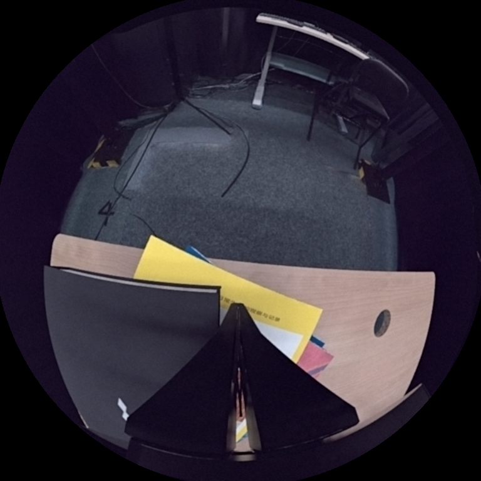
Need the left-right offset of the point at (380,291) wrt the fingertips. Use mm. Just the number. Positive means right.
221
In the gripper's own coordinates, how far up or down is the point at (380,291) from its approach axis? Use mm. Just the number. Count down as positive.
70
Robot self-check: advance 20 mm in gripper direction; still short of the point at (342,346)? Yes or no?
yes
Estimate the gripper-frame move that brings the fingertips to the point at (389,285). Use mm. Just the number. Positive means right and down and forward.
(247, 66, 72)
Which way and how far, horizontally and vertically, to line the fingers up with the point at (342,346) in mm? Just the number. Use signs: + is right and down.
(144, 126)
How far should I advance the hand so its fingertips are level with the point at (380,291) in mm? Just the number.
68
